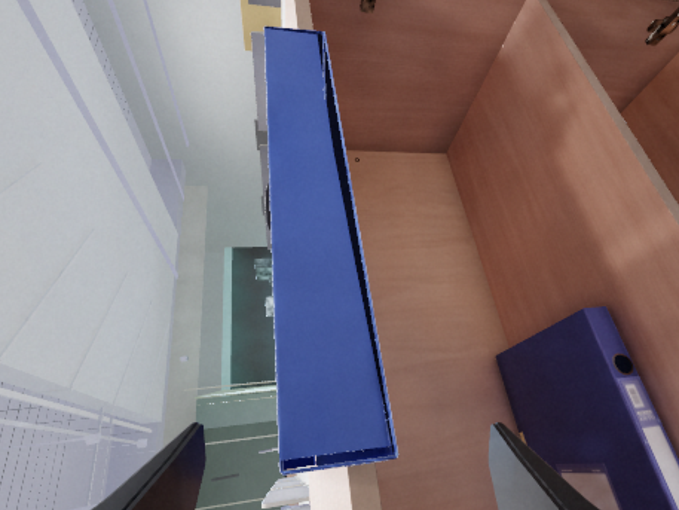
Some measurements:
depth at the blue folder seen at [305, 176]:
167 mm
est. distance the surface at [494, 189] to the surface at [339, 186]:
665 mm
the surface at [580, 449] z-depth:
470 mm
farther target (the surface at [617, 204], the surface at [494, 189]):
the surface at [494, 189]
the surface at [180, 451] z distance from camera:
77 mm
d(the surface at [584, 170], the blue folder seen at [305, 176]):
523 mm
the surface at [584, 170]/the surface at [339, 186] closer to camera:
the surface at [339, 186]
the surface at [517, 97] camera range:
674 mm
